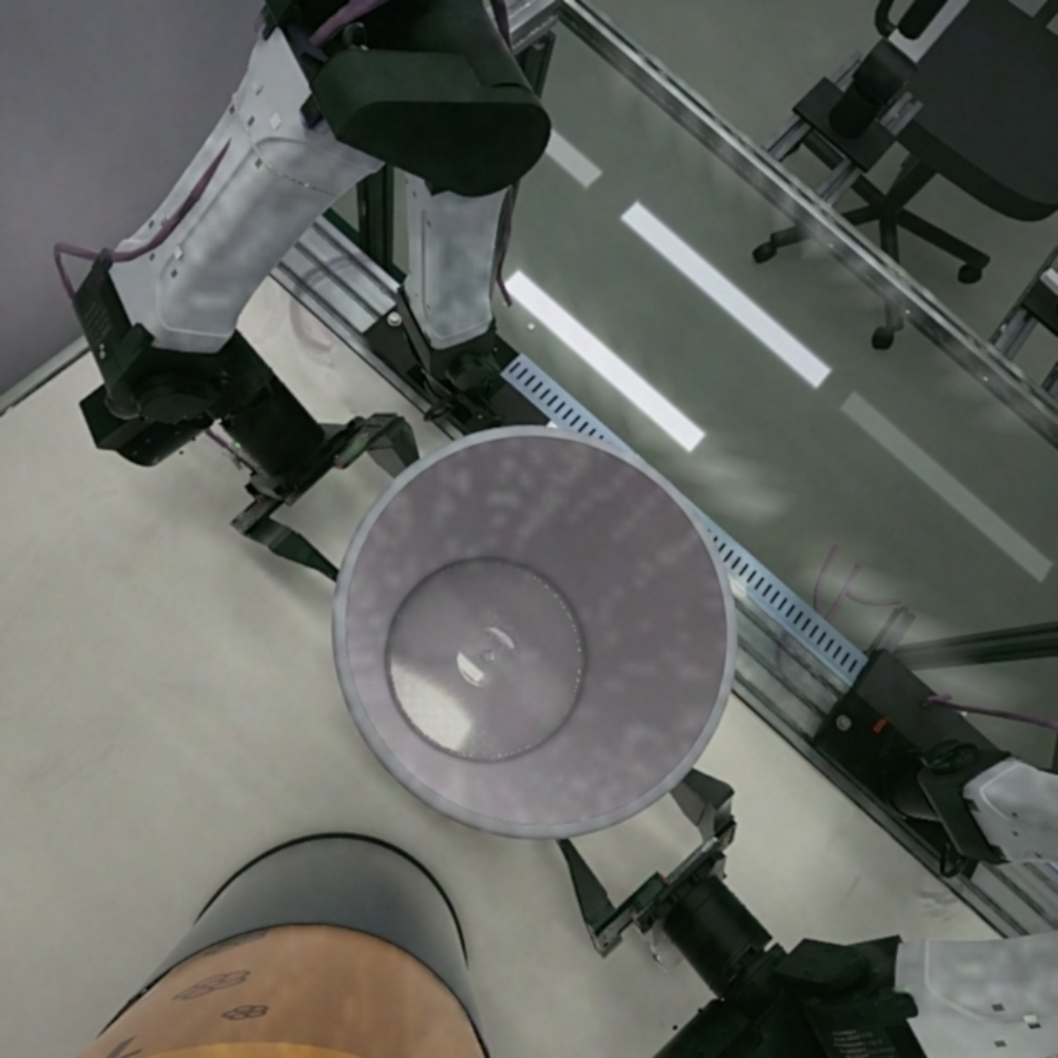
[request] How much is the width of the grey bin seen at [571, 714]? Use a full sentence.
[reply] The real width of the grey bin seen at [571, 714] is roughly 9.8 inches.
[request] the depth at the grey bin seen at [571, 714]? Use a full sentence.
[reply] The picture puts the grey bin seen at [571, 714] at a depth of 27.2 inches.
